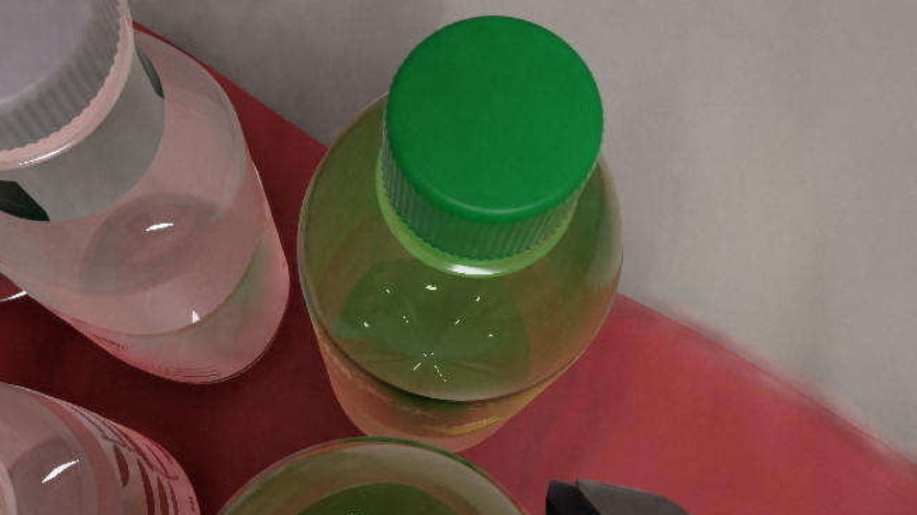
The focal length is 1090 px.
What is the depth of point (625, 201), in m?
0.36
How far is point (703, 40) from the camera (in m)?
0.38
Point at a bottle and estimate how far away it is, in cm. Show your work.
Pixel: (197, 265)
Edge pixels: (4, 274), (248, 152)
Size in pixels = sqrt((248 - 4)**2 + (274 - 152)**2) = 273 px
Actual size ~ 5.5 cm
Distance = focal length * actual size / size in pixels = 1090 * 5.5 / 273 = 22.0 cm
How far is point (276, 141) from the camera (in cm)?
36.8
